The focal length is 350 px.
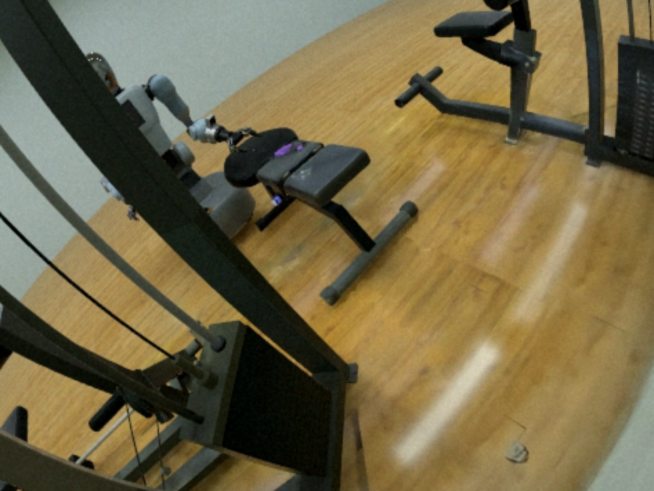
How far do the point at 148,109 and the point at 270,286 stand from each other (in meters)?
1.18

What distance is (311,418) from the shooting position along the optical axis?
80.5cm

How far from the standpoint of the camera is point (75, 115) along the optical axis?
420mm

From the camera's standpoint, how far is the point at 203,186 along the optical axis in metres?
1.76

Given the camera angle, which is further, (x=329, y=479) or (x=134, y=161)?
(x=329, y=479)

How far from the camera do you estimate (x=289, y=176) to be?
3.903 ft

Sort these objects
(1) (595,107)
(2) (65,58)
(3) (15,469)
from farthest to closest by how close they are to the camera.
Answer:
(1) (595,107)
(2) (65,58)
(3) (15,469)

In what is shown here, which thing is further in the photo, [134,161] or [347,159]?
[347,159]

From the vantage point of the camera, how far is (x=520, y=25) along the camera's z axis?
3.198 feet

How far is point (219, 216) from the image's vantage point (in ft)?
5.63

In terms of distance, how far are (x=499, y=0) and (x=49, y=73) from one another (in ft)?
3.98

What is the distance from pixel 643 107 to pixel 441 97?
41.11 inches

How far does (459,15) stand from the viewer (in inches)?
47.73

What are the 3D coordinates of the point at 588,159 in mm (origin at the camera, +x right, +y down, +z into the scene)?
(1119, -364, 1149)

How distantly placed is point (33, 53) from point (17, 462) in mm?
547

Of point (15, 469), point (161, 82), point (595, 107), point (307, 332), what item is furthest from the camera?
point (161, 82)

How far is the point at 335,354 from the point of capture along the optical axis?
1.00m

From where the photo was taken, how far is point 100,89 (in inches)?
16.45

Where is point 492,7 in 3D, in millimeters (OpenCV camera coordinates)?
(550, -790, 862)

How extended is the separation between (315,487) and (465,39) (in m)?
1.72

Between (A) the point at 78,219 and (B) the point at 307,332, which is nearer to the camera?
(A) the point at 78,219

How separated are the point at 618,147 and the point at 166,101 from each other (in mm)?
2028

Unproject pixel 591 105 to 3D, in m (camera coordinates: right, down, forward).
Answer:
(1.010, -0.532, 0.971)
